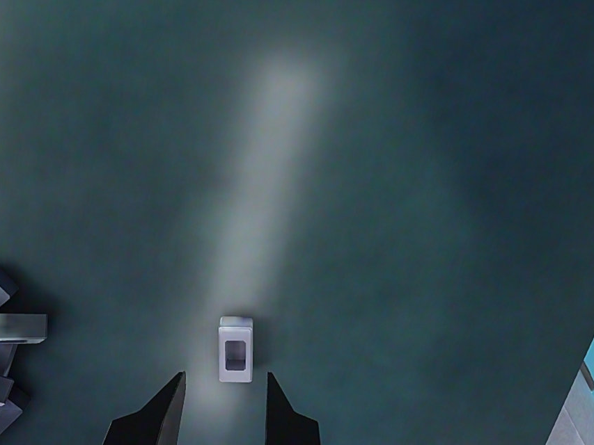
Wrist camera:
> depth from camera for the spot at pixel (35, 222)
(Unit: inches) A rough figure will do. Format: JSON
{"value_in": 7}
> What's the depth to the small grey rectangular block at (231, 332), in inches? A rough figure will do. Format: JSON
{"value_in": 8}
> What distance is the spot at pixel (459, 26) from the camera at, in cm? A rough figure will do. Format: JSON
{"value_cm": 18}
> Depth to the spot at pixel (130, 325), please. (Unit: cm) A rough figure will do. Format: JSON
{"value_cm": 20}
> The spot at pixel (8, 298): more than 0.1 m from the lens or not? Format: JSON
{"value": true}
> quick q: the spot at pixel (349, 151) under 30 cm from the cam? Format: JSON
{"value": true}
